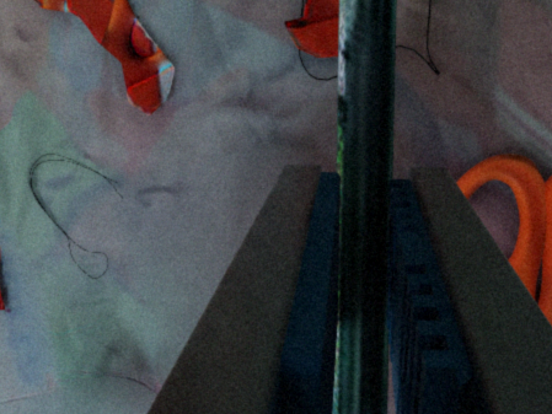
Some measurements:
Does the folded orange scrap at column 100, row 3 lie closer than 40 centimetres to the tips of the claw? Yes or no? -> Yes
